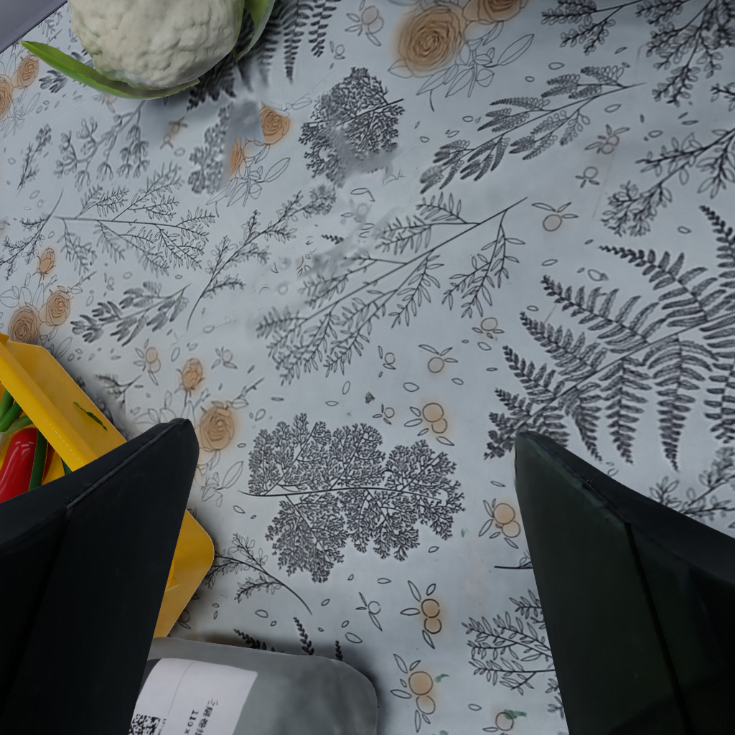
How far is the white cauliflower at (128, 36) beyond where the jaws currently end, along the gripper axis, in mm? I'd say 293 mm.
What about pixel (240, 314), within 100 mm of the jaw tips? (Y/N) N
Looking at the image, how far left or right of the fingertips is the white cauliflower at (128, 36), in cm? Something like 13.3 cm to the left.
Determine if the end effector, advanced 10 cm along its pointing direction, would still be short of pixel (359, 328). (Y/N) Y
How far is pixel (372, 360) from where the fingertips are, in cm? It measures 21.4 cm.
